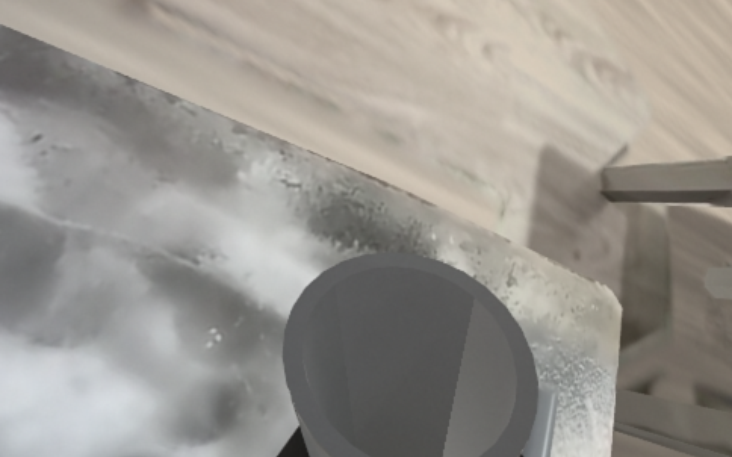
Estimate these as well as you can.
[INFO] distance camera to the surface at [404, 289]: 2.7 inches.
[INFO] the surface at [446, 357]–the surface at [377, 436] distance: 1.5 inches.
[INFO] the surface at [446, 357] z-depth: 2.9 inches.
[INFO] Euclidean the surface at [404, 289]–the surface at [427, 271]: 0.2 inches.
[INFO] depth to the surface at [501, 383]: 2.4 inches.
[INFO] the surface at [403, 333]-the surface at [377, 436] closer to camera: The surface at [403, 333].
